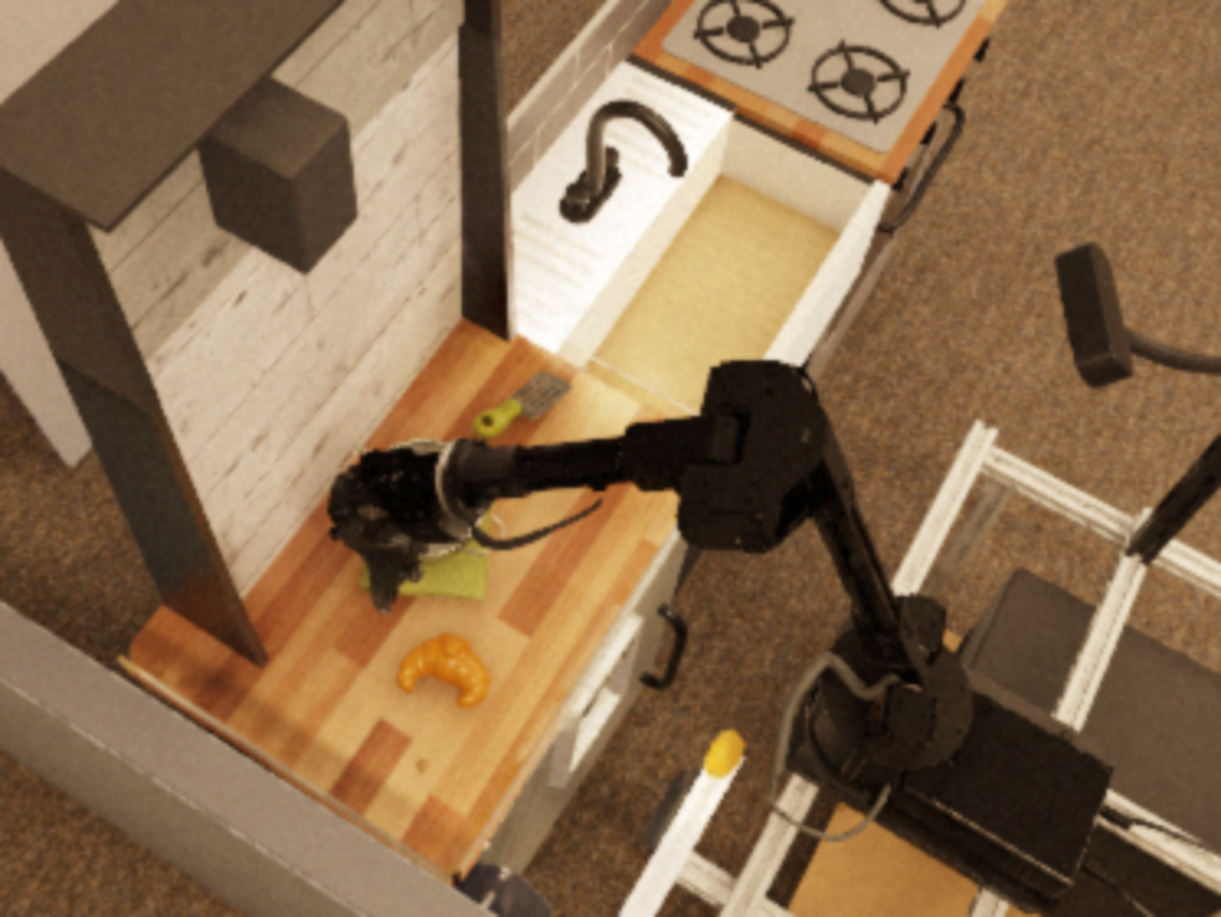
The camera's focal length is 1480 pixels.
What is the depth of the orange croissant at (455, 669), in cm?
105.5
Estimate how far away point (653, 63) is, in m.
1.423
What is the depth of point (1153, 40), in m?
2.224
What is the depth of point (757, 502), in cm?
73.7
